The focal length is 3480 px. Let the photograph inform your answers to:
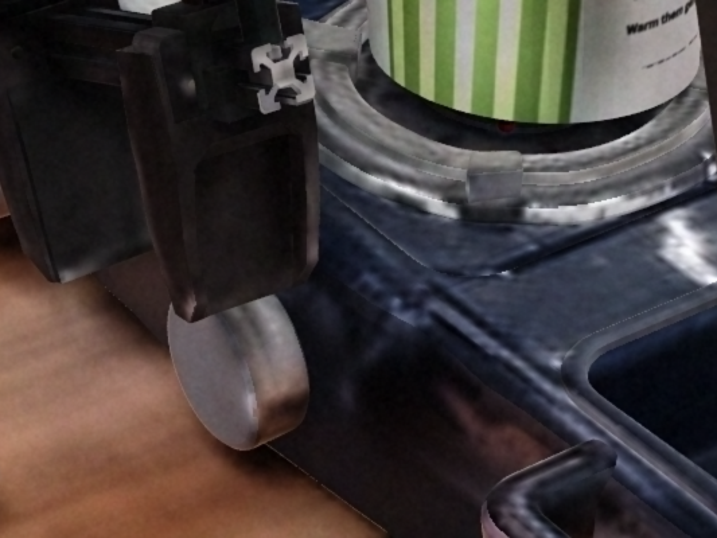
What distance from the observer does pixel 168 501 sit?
618mm

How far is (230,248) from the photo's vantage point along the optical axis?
57.7cm

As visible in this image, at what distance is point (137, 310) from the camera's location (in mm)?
658

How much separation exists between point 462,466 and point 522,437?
0.64 inches

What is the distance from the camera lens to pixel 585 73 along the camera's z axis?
617mm

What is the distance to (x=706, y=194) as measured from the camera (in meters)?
0.620

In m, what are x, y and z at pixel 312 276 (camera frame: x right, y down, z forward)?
(-0.008, 0.001, 0.602)

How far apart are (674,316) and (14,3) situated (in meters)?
0.128

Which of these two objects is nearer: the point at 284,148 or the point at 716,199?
the point at 284,148

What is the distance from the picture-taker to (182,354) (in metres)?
0.617

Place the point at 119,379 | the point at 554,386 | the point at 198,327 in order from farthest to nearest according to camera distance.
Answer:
the point at 119,379 > the point at 198,327 > the point at 554,386

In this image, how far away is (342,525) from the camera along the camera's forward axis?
61.4 cm

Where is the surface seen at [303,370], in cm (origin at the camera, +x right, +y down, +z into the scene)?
(-1.0, 1.8, 60.3)

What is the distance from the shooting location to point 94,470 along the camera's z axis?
62.5 cm

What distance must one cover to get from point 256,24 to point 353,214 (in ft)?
0.224

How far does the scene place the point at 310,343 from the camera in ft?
1.985

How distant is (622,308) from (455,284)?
0.029 metres

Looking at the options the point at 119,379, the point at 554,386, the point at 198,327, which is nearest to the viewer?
the point at 554,386

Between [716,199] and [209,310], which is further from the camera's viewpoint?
[716,199]

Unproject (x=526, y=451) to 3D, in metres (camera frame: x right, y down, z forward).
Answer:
(0.027, 0.030, 0.566)

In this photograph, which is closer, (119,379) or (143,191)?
(143,191)

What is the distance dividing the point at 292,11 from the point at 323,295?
0.183 ft
